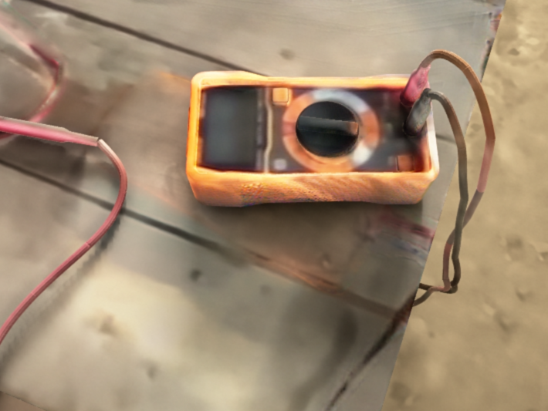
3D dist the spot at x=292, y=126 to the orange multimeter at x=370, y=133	42 mm
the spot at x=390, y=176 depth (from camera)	305 mm
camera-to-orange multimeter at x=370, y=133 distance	317 mm
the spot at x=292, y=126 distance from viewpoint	318 mm
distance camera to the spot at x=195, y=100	321 mm
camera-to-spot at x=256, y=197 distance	327 mm
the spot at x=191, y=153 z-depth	310 mm
